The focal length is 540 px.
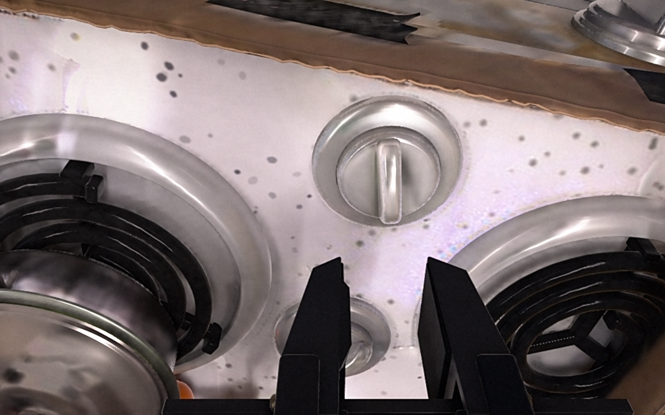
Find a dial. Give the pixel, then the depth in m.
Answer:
[382,171], 0.168 m

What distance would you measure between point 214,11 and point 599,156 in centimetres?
13.8

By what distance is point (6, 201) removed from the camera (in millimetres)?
174

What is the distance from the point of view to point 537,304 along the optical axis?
0.670 feet

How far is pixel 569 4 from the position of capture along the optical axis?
26.1 centimetres

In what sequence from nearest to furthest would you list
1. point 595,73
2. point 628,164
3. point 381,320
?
point 595,73 → point 628,164 → point 381,320

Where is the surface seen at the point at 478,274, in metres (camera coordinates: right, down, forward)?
(0.055, 0.025, 0.206)

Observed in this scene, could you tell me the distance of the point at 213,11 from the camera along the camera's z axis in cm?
12.3

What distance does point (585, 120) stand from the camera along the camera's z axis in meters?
0.18

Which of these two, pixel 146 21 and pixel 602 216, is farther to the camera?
pixel 602 216

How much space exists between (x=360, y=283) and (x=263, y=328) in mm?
49

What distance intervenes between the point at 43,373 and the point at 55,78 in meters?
0.09

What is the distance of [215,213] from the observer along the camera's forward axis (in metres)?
0.19

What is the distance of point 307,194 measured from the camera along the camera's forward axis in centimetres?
19.6

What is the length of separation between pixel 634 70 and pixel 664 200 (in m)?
0.06

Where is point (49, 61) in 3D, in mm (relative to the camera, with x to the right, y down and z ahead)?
(-86, -45, 165)

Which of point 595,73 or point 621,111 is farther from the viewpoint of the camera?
point 595,73

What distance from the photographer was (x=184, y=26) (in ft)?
0.38
